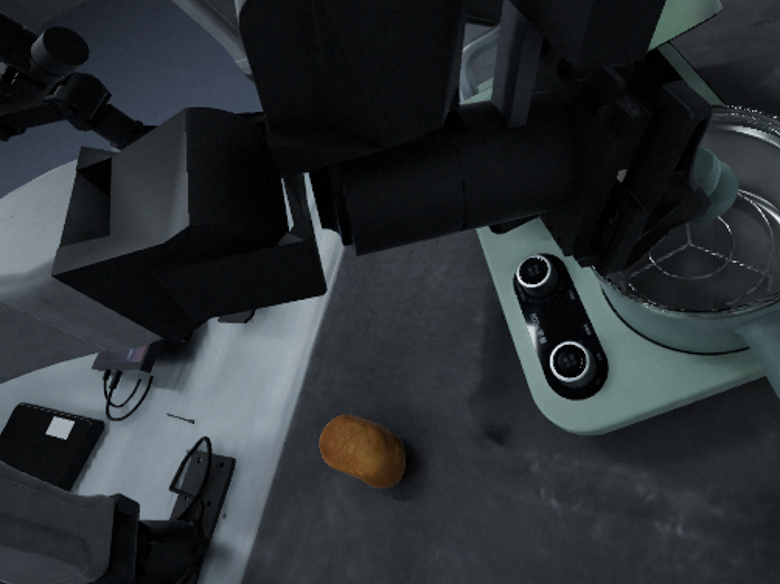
How far does the brown potato extend at its longest? Answer: Approximately 89 mm
